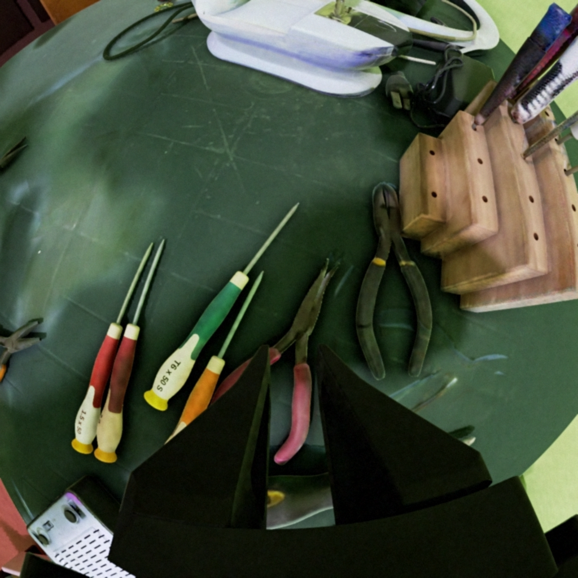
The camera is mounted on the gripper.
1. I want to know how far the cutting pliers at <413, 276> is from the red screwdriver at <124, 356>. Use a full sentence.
The segment joining the cutting pliers at <413, 276> and the red screwdriver at <124, 356> has a length of 0.165 m.
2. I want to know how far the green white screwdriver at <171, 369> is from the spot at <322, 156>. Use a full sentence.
The segment joining the green white screwdriver at <171, 369> and the spot at <322, 156> has a length of 0.151 m.
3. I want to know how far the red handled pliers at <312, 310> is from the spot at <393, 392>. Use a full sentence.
The segment joining the red handled pliers at <312, 310> and the spot at <393, 392> has a length of 0.067 m.
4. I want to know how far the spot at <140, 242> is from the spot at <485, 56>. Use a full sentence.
The segment joining the spot at <140, 242> and the spot at <485, 56> has a length of 0.402 m.
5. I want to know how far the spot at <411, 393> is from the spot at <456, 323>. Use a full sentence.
The segment joining the spot at <411, 393> and the spot at <456, 323> has a length of 0.051 m.
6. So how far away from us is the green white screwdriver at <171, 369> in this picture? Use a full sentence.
The green white screwdriver at <171, 369> appears at a camera distance of 0.133 m.
